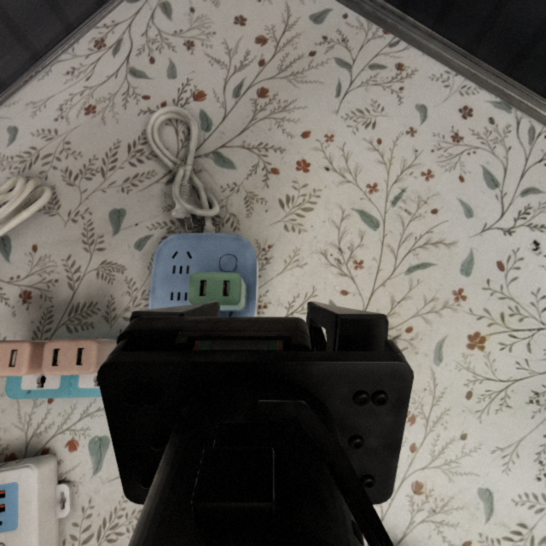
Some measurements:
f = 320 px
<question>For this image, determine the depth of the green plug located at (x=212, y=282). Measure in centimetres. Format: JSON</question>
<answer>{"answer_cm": 24.7}</answer>
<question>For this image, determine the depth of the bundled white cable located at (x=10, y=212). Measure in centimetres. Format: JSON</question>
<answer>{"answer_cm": 33.1}</answer>
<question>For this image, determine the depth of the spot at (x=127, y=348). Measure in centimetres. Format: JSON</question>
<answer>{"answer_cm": 11.1}</answer>
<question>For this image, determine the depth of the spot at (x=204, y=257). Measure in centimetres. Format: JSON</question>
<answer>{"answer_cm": 29.9}</answer>
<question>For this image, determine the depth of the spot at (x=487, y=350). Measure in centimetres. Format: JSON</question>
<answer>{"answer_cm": 30.6}</answer>
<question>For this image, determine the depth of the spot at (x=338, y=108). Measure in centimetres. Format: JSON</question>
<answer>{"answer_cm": 36.8}</answer>
